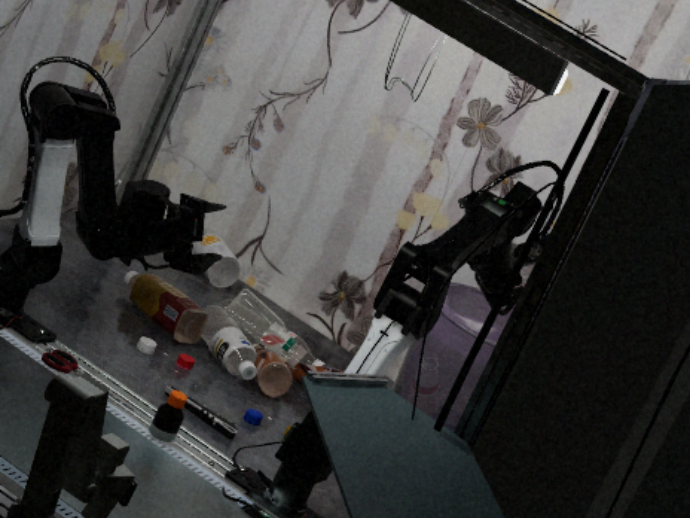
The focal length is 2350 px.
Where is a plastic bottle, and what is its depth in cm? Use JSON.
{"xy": [150, 288], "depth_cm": 419.0}
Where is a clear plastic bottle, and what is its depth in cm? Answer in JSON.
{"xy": [229, 334], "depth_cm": 414.8}
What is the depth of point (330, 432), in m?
3.11
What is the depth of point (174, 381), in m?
4.01
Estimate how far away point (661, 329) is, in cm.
374.9
